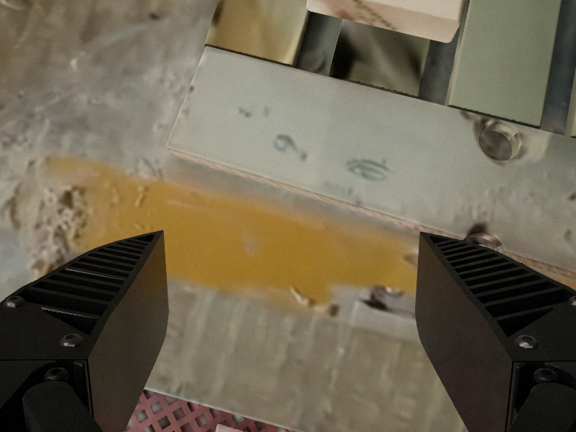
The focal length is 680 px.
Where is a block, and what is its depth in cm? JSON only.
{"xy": [512, 18], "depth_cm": 35.3}
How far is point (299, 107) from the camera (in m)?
0.338
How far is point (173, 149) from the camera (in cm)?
33.1
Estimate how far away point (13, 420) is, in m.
0.103
